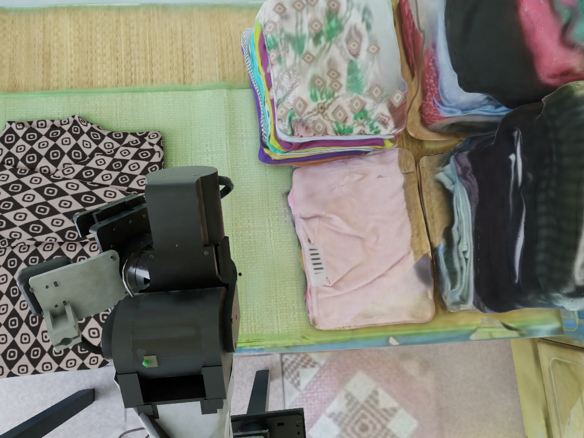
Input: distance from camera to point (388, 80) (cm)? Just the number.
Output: 67.5
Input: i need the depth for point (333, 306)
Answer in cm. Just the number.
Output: 76.0
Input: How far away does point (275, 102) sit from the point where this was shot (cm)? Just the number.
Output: 66.9
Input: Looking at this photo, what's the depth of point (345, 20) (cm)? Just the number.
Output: 69.5
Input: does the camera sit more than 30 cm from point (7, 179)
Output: Yep
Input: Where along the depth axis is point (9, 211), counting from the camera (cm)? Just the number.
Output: 79.3
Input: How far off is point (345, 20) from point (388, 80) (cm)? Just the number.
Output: 14.6
